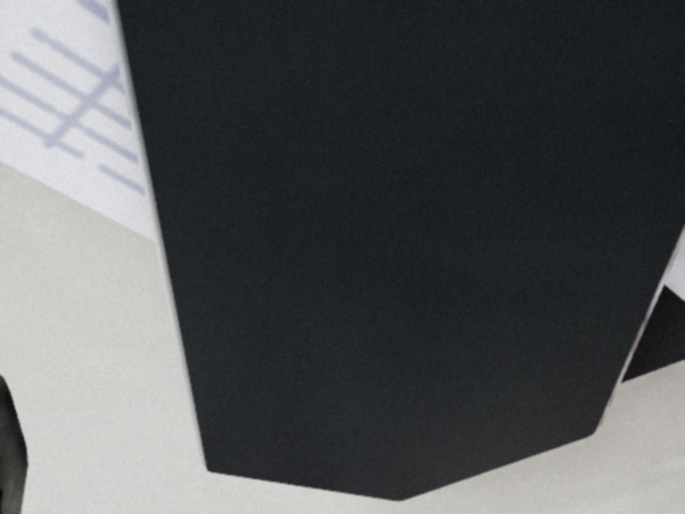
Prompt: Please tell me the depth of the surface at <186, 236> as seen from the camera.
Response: 12.0 centimetres

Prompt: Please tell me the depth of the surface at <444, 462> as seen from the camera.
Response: 18.6 centimetres

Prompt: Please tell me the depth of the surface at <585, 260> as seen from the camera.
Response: 12.3 centimetres

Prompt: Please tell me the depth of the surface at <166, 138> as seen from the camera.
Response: 10.4 centimetres

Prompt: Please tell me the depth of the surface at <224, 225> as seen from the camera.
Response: 11.8 centimetres

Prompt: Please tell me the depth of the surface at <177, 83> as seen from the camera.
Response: 9.7 centimetres

